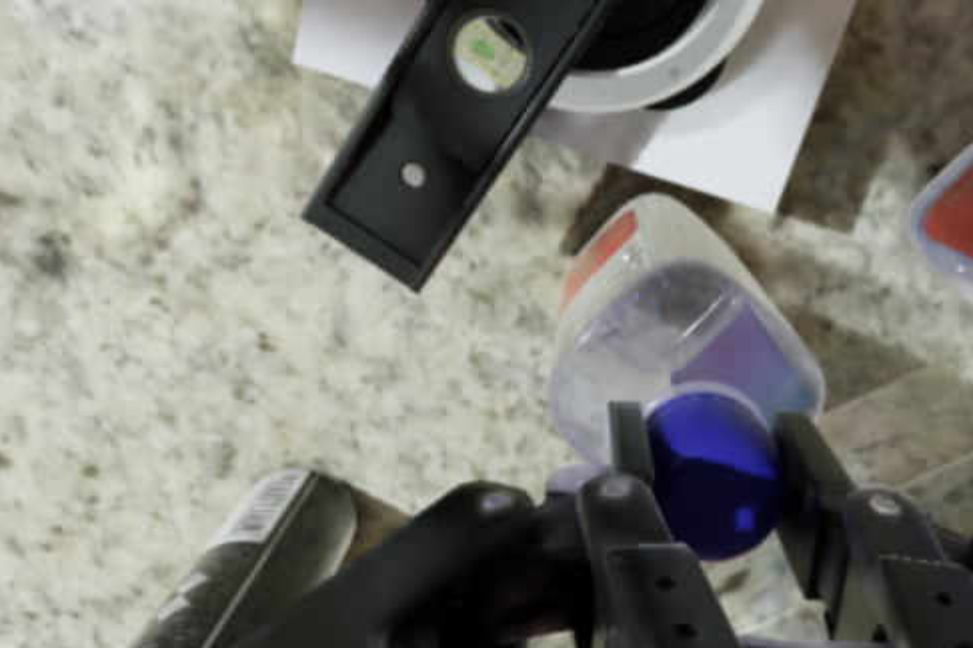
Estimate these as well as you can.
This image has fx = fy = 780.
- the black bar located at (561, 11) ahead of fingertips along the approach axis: 6.0 cm
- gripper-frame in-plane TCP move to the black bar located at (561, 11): left 3.1 cm and up 9.3 cm
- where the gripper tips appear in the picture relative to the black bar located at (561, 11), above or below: below
